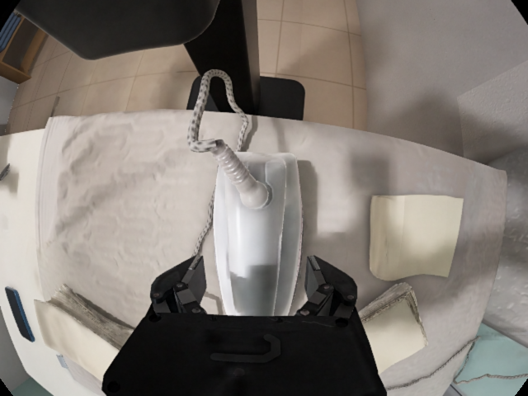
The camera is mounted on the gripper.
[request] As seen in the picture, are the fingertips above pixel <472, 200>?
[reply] no
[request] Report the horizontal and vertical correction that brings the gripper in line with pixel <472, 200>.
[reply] 35.5cm to the right; 3.2cm up
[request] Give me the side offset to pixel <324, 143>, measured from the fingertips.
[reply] 7.9cm to the right
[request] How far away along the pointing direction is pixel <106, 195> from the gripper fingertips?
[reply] 9.6cm
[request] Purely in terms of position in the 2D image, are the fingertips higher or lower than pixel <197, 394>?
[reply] higher
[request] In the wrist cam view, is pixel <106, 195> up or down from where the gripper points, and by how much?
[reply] 4.0cm up
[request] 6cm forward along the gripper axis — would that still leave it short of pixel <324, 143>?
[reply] yes
